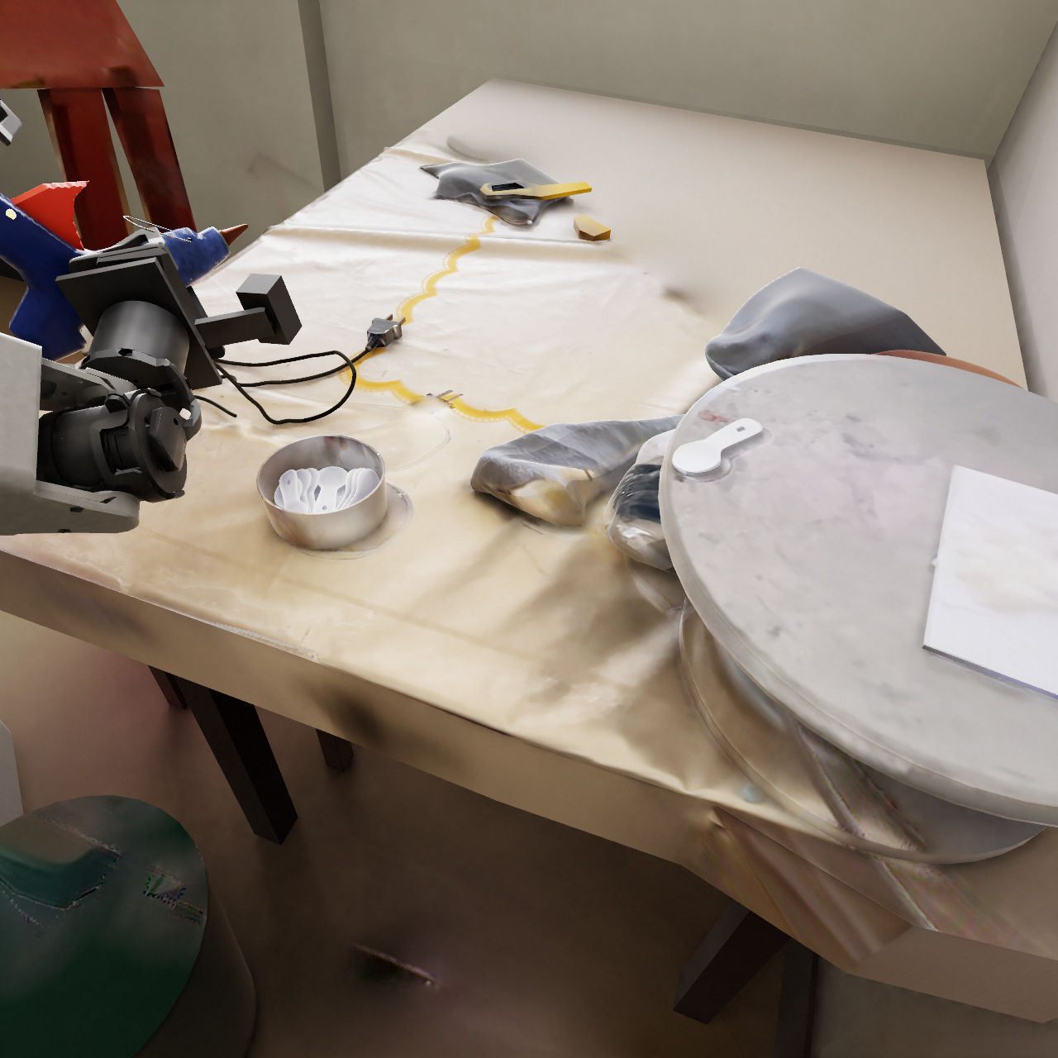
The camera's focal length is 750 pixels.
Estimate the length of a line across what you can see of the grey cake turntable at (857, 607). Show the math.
Actual span ≈ 33.0 cm
Edge pixels: (857, 353), (857, 847)
Apparent span = 847 − 353 = 494 px
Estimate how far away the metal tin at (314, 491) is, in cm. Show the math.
Actual span ≈ 10.0 cm
Edge pixels: (260, 495), (385, 488)
Apparent span = √((385 − 260)² + (495 − 488)²) = 125 px
Distance = focal length × actual span / apparent span = 750 × 10.0 / 125 = 60.0 cm
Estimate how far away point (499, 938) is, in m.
1.121
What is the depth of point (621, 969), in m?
1.101
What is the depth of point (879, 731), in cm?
33.0
